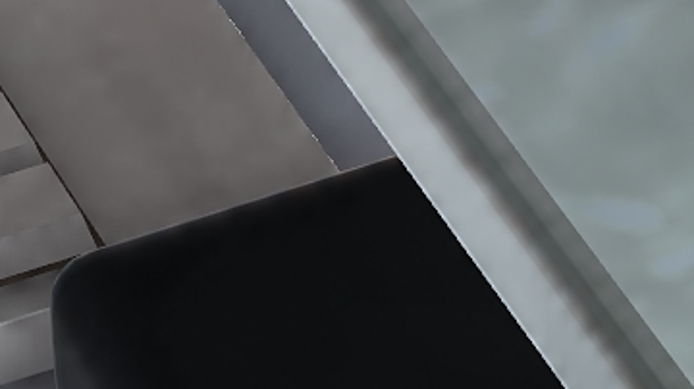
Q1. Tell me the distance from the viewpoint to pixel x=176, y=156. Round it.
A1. 89 cm

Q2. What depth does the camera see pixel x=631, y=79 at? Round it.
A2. 55 cm

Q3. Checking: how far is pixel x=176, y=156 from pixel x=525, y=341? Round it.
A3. 9 cm

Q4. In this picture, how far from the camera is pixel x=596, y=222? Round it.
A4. 54 cm

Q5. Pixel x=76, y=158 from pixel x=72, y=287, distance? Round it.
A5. 5 cm

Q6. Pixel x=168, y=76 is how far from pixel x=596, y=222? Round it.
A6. 37 cm

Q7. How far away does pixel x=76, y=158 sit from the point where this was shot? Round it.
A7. 89 cm

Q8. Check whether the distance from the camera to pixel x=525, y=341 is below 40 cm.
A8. No

